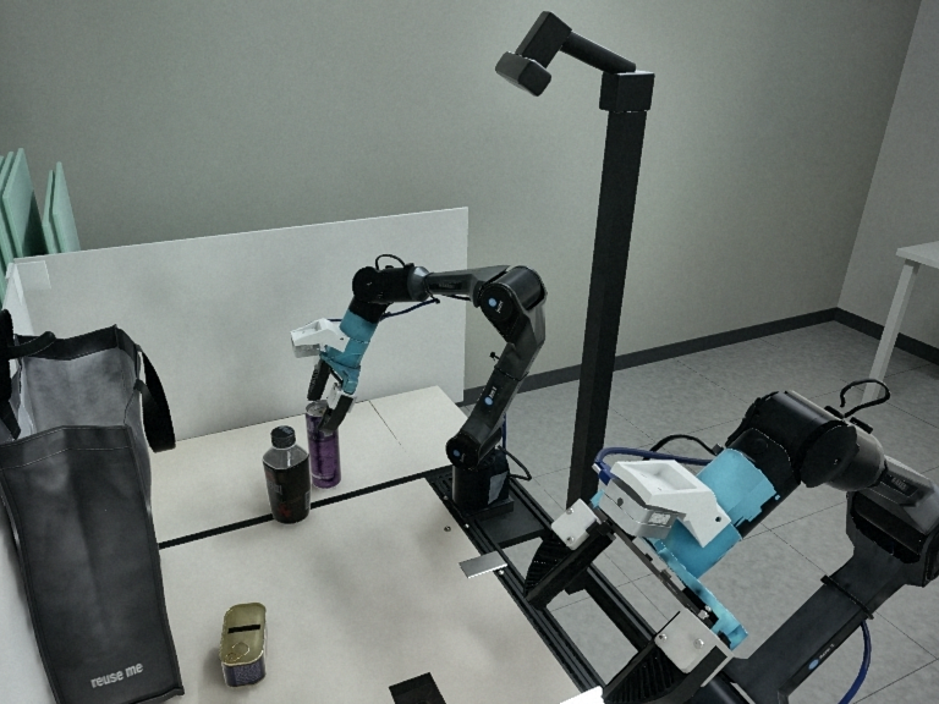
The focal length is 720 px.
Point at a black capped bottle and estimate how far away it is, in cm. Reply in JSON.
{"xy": [291, 495], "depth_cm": 117.7}
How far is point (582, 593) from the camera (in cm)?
223.2
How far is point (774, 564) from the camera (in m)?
2.357
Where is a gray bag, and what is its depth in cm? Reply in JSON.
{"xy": [86, 498], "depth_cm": 77.2}
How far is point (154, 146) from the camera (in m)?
2.278
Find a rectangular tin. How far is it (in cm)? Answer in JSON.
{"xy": [241, 655], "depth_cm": 91.2}
